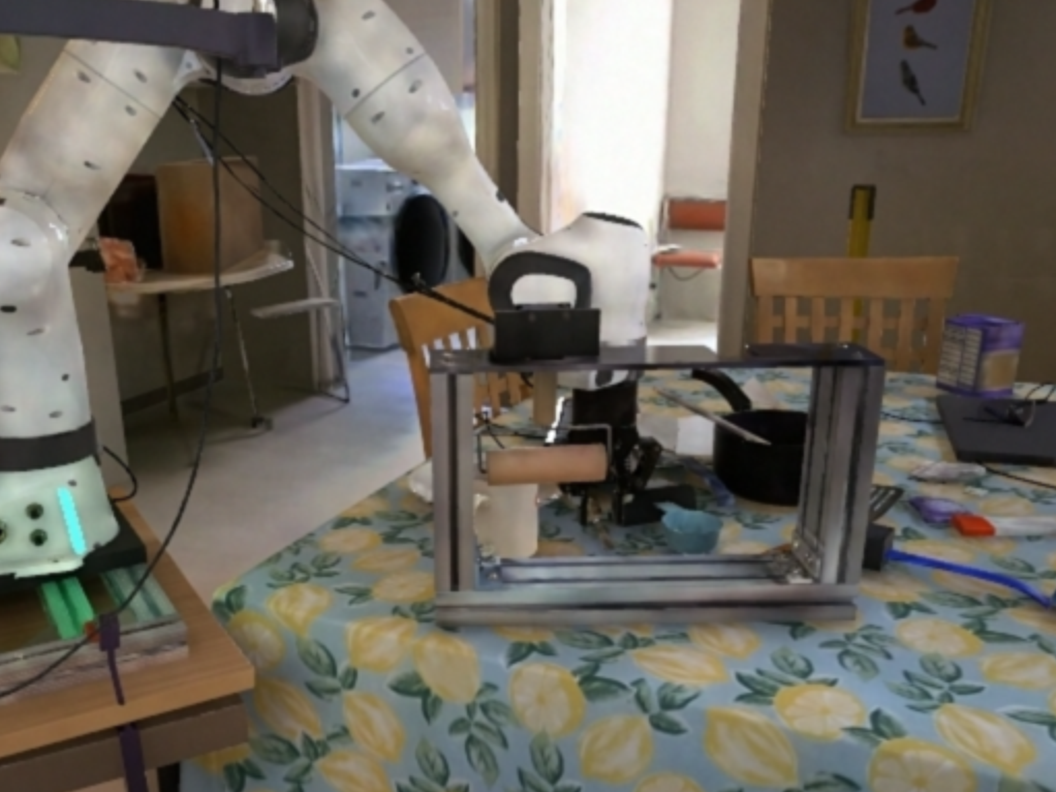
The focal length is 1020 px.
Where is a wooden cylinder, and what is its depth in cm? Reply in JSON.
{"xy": [563, 460], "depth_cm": 100.6}
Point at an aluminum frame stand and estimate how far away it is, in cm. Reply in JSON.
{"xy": [846, 412], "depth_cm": 95.6}
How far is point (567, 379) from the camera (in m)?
1.10
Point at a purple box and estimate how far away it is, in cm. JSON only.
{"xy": [970, 362], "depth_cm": 180.6}
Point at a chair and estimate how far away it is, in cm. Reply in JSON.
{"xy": [809, 276], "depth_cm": 222.1}
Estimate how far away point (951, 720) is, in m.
0.85
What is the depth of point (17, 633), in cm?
106.7
